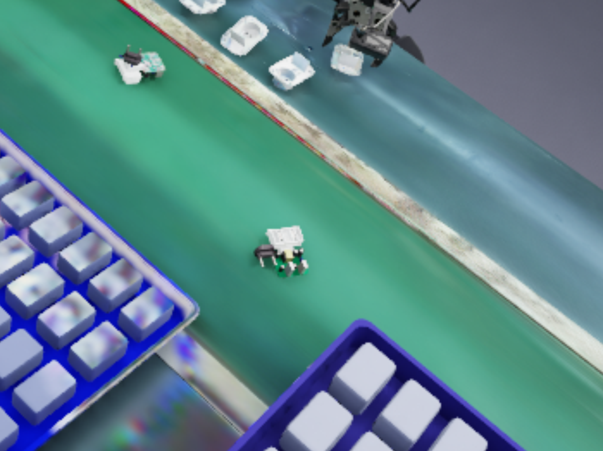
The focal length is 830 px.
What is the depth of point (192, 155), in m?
1.252
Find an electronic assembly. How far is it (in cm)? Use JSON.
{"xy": [286, 238], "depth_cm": 116.4}
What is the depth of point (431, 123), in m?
1.491
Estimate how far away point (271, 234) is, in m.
1.151
